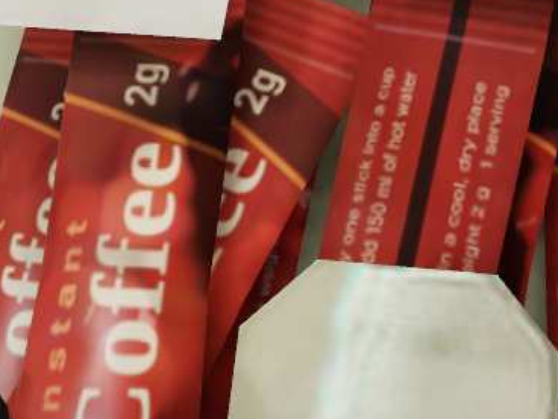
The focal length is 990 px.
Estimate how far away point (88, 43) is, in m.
0.143
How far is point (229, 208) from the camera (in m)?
0.139
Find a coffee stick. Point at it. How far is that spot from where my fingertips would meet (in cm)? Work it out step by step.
Where the fingertips would meet: pixel (389, 301), depth: about 10.2 cm
Coffee stick: pixel (426, 185), depth: about 13.1 cm
Forward = object depth - fingertip depth = 13.1 - 10.2 = 2.9 cm
Right of the fingertips: about 0.5 cm
Down from the fingertips: about -1.3 cm
Straight-line distance = sqrt(forward^2 + right^2 + down^2) = sqrt(2.9^2 + 0.5^2 + (-1.3)^2) = 3.2 cm
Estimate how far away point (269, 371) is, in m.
0.120
